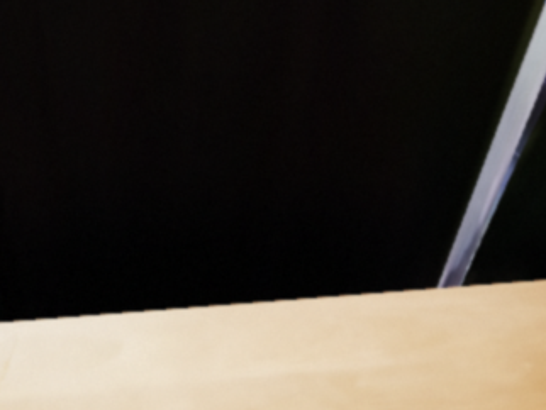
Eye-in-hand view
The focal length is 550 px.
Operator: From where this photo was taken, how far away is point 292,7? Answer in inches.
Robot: 23.5 in
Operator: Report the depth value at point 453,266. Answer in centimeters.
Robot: 73.2 cm
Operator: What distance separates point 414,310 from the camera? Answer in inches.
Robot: 17.9 in
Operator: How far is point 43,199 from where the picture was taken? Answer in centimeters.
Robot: 65.8 cm
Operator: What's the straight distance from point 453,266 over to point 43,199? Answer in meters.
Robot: 0.520 m
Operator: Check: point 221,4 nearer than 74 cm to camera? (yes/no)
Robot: yes
